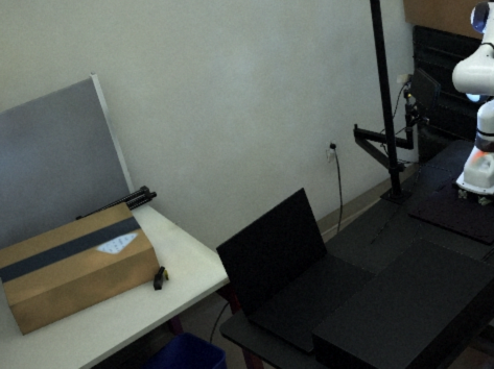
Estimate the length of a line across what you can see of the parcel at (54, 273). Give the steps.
True size ≈ 47.3 cm
Edges: (6, 295), (145, 235)
Size in the image = √((145 - 6)² + (295 - 235)²) = 151 px
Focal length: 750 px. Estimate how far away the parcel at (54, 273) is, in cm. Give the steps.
Depth = focal length · true size / size in the image = 750 · 47.3 / 151 = 234.9 cm
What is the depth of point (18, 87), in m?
2.611
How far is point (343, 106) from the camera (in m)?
3.692
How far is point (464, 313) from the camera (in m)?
1.864
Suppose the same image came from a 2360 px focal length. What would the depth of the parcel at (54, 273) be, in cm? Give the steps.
Depth = focal length · true size / size in the image = 2360 · 47.3 / 151 = 739.3 cm
